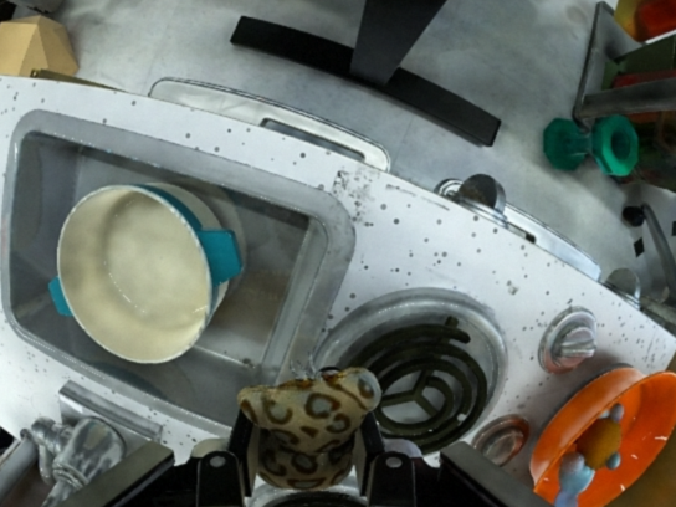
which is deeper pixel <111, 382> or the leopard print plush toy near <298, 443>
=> Pixel <111, 382>
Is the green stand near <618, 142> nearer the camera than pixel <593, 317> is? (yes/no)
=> No
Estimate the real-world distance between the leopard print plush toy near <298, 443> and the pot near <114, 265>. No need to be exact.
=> 23 centimeters
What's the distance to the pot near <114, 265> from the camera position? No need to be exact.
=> 24 centimeters
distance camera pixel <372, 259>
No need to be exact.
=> 19 centimeters
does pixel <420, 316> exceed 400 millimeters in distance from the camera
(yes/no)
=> No
